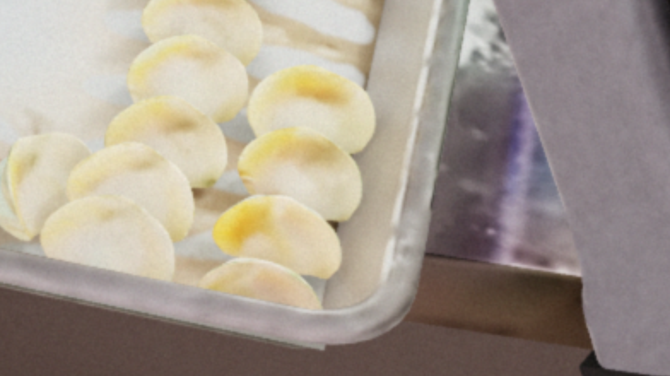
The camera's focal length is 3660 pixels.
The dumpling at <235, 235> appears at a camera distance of 1.44 m.
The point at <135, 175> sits 1.44 m from the camera.
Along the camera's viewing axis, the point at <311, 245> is 1.44 m out.
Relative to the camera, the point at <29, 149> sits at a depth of 1.44 m.
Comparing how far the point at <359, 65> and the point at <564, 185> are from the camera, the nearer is the point at <564, 185>.
